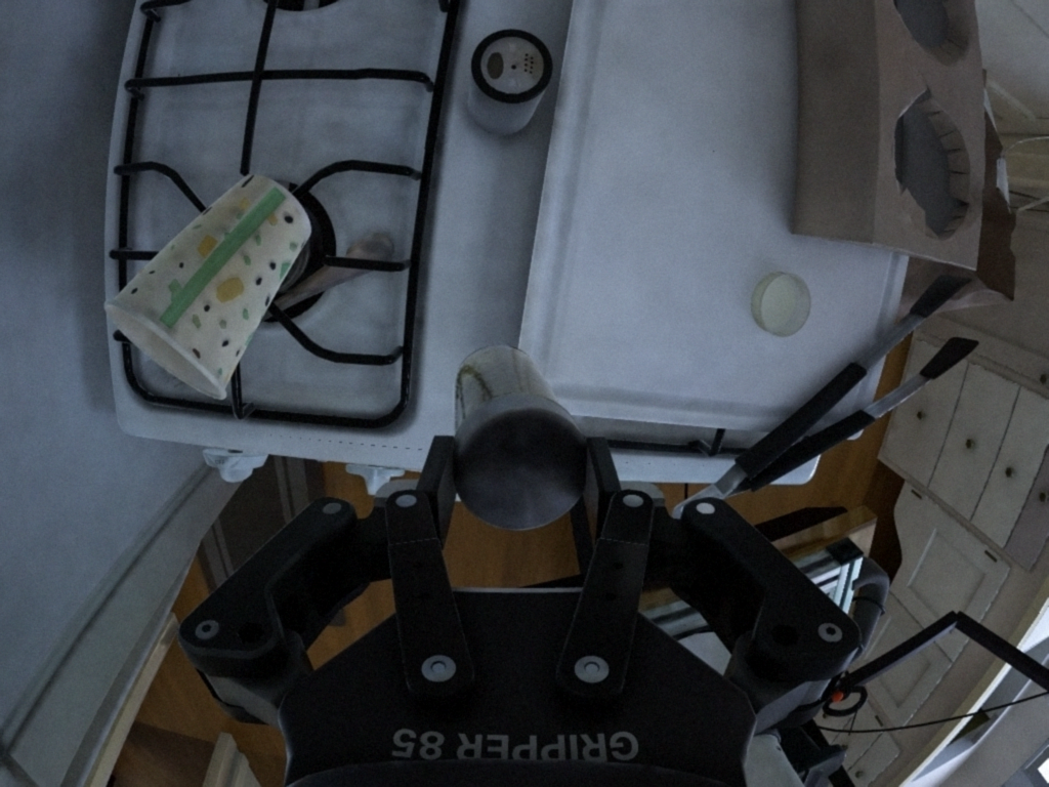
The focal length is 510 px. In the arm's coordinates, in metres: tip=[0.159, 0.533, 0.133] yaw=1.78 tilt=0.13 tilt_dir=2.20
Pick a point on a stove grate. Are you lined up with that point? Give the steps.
Stove grate: at (411, 306)
Where the gripper would land: (503, 387)
Error right in the image ~ -0.052 m
Error up in the image ~ 0.025 m
Image right, in the arm's axes = (cos(yaw), sin(yaw)) = (cos(1.78), sin(1.78)) = (-0.208, 0.978)
Image up, in the arm's axes = (-sin(yaw), cos(yaw)) = (-0.978, -0.208)
Move = error right * image right + error up * image up = -0.052 * (-0.208, 0.978) + 0.025 * (-0.978, -0.208) = (-0.014, -0.056) m
New position = tip + move = (0.159, 0.533) + (-0.014, -0.056) = (0.145, 0.477) m
Length of the move = sqrt((-0.014)**2 + (-0.056)**2) = 0.058 m
Lined up (within 0.02 m)? 0.058 >= 0.02, so no
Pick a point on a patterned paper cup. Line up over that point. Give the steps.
Patterned paper cup: at (198, 335)
Where the gripper would land: (503, 387)
Error right in the image ~ -0.148 m
Error up in the image ~ 0.035 m
Image right, in the arm's axes = (cos(yaw), sin(yaw)) = (cos(1.78), sin(1.78)) = (-0.208, 0.978)
Image up, in the arm's axes = (-sin(yaw), cos(yaw)) = (-0.978, -0.208)
Move = error right * image right + error up * image up = -0.148 * (-0.208, 0.978) + 0.035 * (-0.978, -0.208) = (-0.003, -0.152) m
New position = tip + move = (0.159, 0.533) + (-0.003, -0.152) = (0.156, 0.381) m
Length of the move = sqrt((-0.003)**2 + (-0.152)**2) = 0.152 m
Lined up before moving (within 0.02 m)? 0.152 >= 0.02, so no
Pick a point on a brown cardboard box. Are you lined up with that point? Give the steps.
Brown cardboard box: at (869, 175)
Where the gripper would land: (503, 387)
Error right in the image ~ 0.194 m
Error up in the image ~ 0.117 m
Image right, in the arm's axes = (cos(yaw), sin(yaw)) = (cos(1.78), sin(1.78)) = (-0.208, 0.978)
Image up, in the arm's axes = (-sin(yaw), cos(yaw)) = (-0.978, -0.208)
Move = error right * image right + error up * image up = 0.194 * (-0.208, 0.978) + 0.117 * (-0.978, -0.208) = (-0.155, 0.165) m
New position = tip + move = (0.159, 0.533) + (-0.155, 0.165) = (0.004, 0.698) m
Length of the move = sqrt((-0.155)**2 + 0.165**2) = 0.226 m
Lined up (within 0.02 m)? 0.226 >= 0.02, so no
